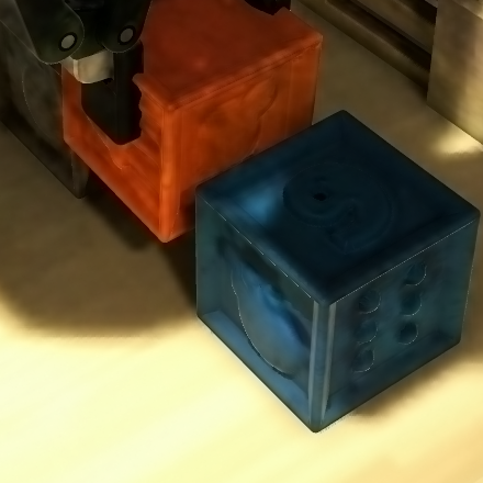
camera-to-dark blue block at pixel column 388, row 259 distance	35 cm
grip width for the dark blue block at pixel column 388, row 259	8 cm
